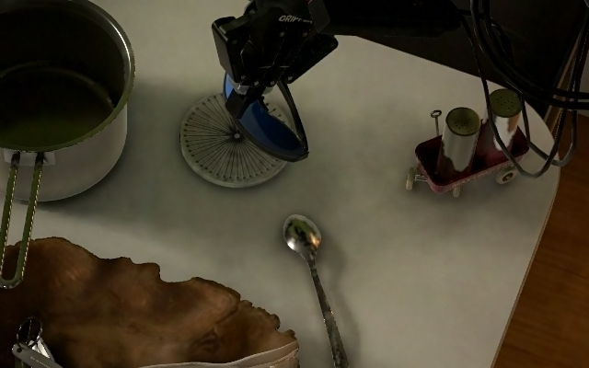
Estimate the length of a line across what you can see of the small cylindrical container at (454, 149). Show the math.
Actual span ≈ 3.1 cm
Edges: (440, 142), (475, 149)
Span in the image = sqrt((475 - 440)^2 + (149 - 142)^2) = 36 px
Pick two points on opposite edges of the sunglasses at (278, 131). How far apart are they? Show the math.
Actual span ≈ 6.8 cm
Edges: (255, 96), (298, 161)
Span in the image = sqrt((298 - 255)^2 + (161 - 96)^2) = 78 px
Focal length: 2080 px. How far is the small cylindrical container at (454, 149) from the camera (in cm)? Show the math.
Depth = focal length * actual span / span in the image = 2080 * 3.1 / 36 = 179.1 cm
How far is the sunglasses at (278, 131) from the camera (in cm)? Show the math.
Depth = focal length * actual span / span in the image = 2080 * 6.8 / 78 = 181.3 cm
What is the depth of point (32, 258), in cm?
180.8
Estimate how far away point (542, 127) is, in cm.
195.4
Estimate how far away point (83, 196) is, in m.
1.891
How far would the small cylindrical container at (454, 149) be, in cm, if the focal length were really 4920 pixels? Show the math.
Depth = focal length * actual span / span in the image = 4920 * 3.1 / 36 = 423.7 cm
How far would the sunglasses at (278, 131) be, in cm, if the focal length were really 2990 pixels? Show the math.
Depth = focal length * actual span / span in the image = 2990 * 6.8 / 78 = 260.7 cm
